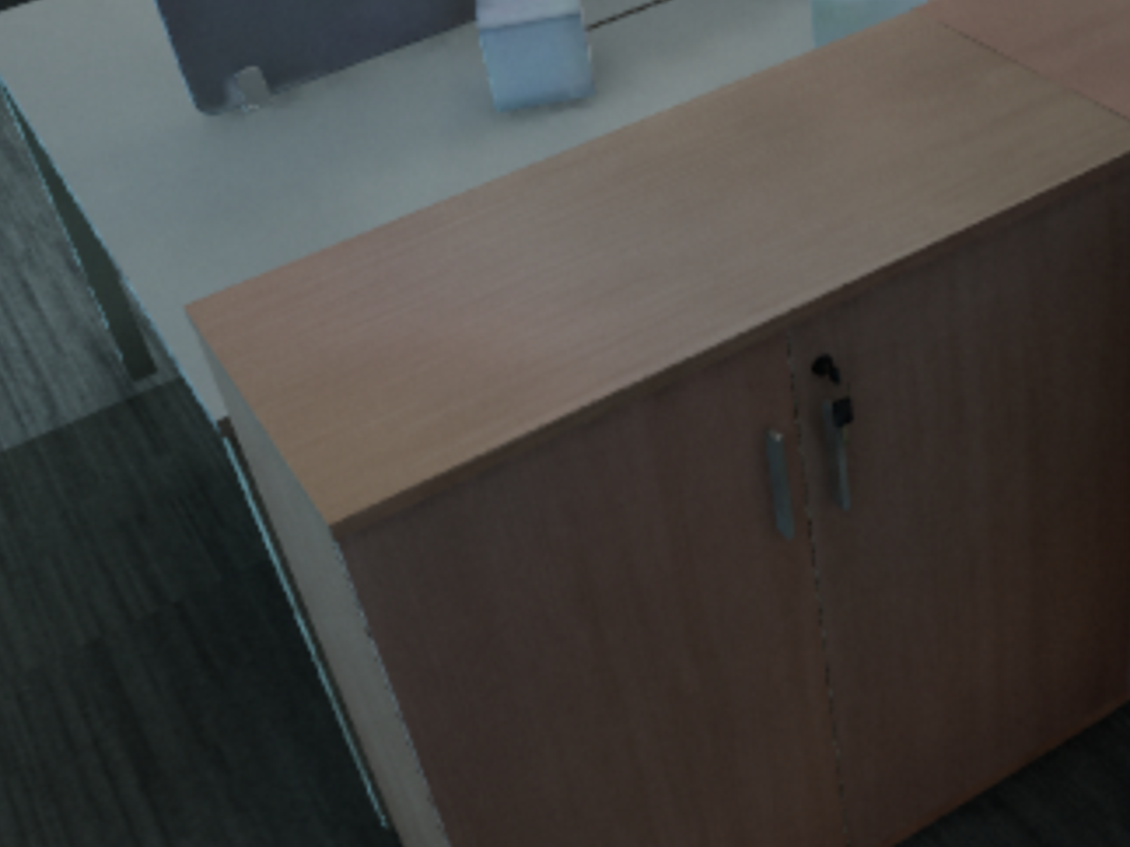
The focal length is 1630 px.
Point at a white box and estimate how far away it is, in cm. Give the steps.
Position in the image: (544, 12)
Endpoints: (483, 50), (587, 32)
Span in the image = √((587 − 483)² + (50 − 32)²) = 106 px
Actual span ≈ 13.7 cm
Depth = focal length × actual span / span in the image = 1630 × 13.7 / 106 = 210.7 cm
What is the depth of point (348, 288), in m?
1.607
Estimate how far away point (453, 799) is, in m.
1.583
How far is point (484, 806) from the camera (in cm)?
161.2
